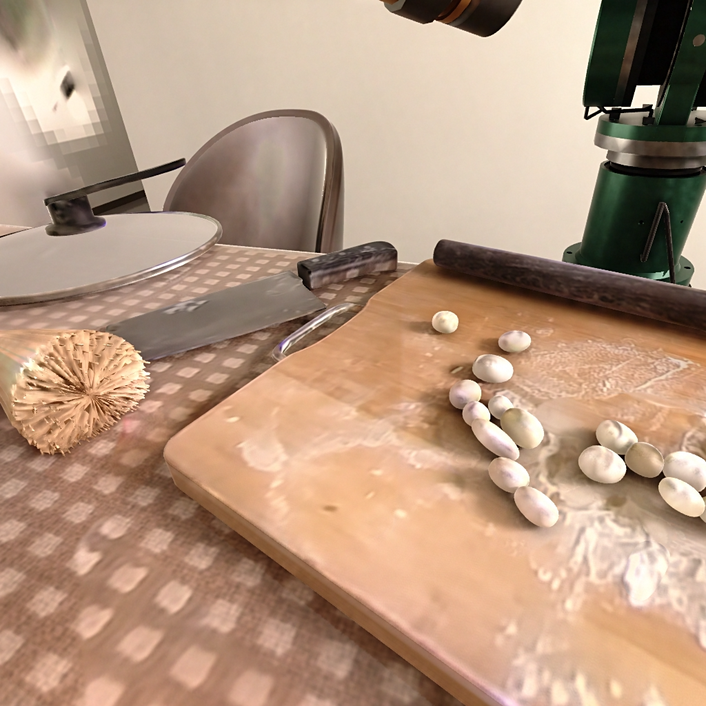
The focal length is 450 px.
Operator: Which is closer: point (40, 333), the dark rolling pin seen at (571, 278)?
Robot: Point (40, 333)
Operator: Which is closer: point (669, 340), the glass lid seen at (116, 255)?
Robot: Point (669, 340)
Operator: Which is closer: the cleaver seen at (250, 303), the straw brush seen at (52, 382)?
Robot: The straw brush
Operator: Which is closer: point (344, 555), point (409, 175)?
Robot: Point (344, 555)
